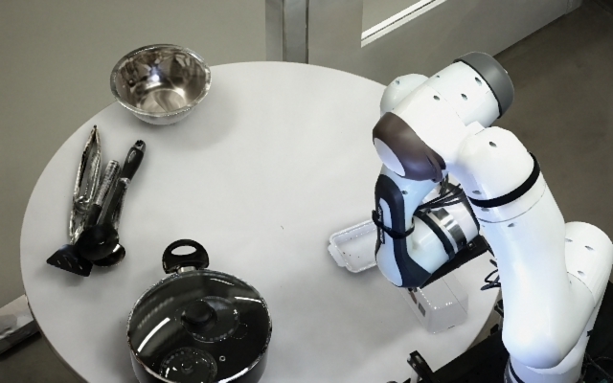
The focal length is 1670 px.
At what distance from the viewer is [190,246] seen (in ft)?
10.253

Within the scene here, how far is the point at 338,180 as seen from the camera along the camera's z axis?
127.40 inches

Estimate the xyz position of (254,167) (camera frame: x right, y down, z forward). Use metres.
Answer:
(-0.102, -0.048, 3.257)

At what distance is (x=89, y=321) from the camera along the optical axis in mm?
3010

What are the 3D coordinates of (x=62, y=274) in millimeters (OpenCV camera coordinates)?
(-449, 153, 3080)

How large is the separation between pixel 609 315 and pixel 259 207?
2.313 ft

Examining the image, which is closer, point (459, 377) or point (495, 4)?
point (459, 377)

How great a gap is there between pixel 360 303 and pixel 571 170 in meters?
1.330

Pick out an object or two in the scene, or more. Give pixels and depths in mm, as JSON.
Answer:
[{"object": "steel bowl", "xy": [157, 68], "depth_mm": 3385}, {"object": "black kitchen utensil", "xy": [99, 235], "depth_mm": 3130}, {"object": "black cooking pot", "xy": [168, 260], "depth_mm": 2964}, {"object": "slotted turner", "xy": [95, 215], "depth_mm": 3142}]

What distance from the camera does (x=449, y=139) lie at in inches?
91.44

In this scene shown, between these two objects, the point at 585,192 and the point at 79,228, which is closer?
the point at 79,228

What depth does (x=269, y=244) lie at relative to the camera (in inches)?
123.22

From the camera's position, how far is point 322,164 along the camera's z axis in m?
3.263

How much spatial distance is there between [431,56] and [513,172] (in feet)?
6.554

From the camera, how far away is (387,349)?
2976 mm

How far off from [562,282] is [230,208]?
96.5 centimetres

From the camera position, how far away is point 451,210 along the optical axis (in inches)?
106.01

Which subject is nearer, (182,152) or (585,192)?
(182,152)
